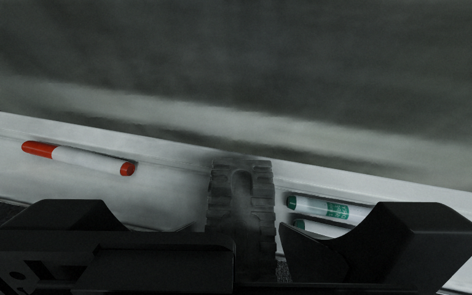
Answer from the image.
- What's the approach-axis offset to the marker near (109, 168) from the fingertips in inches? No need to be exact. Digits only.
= 2
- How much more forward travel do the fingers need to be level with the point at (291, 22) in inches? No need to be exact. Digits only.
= 11
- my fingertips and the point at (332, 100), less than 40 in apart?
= yes
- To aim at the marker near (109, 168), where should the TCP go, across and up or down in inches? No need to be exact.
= 6 to the left, 1 up
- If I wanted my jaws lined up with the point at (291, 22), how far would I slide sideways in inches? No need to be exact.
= 4 to the right
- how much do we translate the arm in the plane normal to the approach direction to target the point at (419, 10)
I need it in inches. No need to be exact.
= 11 to the right, 8 up
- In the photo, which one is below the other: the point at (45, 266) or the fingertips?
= the point at (45, 266)
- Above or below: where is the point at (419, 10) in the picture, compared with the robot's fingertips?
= above
